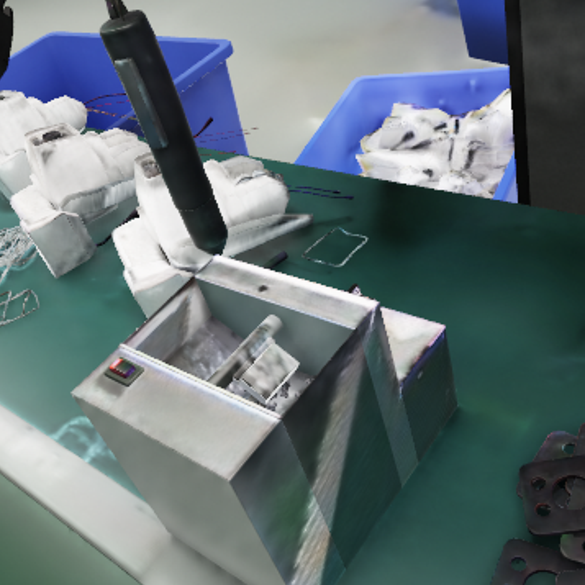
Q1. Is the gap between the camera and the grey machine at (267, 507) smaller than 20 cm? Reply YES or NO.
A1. NO.

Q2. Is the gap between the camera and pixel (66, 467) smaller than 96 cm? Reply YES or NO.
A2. YES.

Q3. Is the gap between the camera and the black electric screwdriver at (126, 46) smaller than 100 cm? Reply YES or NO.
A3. YES.

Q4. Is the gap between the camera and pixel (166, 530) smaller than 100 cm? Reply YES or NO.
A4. YES.

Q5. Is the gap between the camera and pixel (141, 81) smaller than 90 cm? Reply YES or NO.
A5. YES.

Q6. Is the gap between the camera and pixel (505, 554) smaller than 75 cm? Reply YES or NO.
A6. YES.

